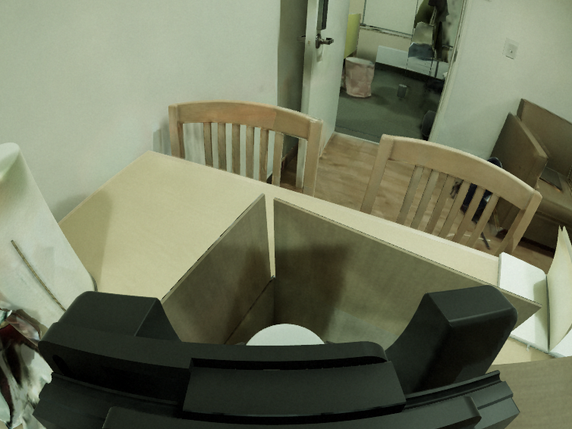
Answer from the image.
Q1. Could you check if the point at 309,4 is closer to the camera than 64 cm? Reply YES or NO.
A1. NO

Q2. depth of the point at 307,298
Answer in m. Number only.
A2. 0.252

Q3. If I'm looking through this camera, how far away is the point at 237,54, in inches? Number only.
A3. 43.1

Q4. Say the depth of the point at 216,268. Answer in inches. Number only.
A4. 6.6

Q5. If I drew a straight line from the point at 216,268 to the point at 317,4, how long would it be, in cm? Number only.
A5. 144.1

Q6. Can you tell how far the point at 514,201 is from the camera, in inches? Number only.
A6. 23.4

